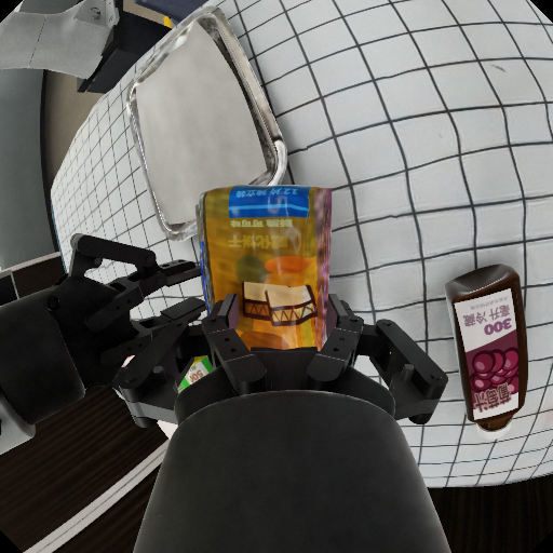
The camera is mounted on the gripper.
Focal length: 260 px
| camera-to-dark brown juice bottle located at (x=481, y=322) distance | 0.128 meters |
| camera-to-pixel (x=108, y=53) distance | 0.277 meters |
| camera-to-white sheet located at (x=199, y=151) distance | 0.244 meters |
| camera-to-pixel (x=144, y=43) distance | 0.319 meters |
